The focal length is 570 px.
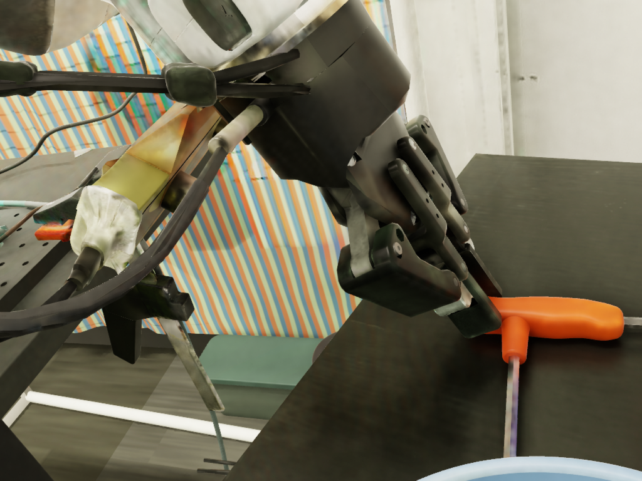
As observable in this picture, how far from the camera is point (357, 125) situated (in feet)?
0.732

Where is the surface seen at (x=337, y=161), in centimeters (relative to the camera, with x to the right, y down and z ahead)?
(0.7, -3.2, 22.9)

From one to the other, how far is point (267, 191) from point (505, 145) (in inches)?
20.73

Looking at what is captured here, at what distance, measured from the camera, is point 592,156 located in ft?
4.128

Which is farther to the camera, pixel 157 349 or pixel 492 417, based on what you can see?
pixel 157 349

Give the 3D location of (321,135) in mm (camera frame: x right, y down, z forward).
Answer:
(0, -41, 224)

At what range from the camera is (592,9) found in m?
1.091

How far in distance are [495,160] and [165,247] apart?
0.369 metres

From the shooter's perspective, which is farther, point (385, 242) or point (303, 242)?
point (303, 242)

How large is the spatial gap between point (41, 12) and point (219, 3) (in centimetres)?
11.8

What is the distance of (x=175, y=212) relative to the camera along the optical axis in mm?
158

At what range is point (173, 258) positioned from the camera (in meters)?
1.515

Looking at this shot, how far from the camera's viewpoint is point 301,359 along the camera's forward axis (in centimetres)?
147.5

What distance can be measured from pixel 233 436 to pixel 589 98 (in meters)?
1.179

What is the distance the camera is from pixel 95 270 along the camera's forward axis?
8.63 inches

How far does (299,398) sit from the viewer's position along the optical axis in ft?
0.992

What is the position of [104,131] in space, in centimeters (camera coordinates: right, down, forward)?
(-50.4, -25.3, 132.8)

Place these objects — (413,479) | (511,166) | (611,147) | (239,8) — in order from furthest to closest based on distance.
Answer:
1. (611,147)
2. (511,166)
3. (413,479)
4. (239,8)

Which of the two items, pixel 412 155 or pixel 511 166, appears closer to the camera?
pixel 412 155

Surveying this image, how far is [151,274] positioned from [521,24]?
97.4 centimetres

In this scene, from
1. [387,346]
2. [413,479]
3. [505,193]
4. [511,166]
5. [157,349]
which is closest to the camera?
[413,479]

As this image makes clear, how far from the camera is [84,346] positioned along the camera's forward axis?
79.98 inches

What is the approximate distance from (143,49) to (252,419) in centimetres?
99.0
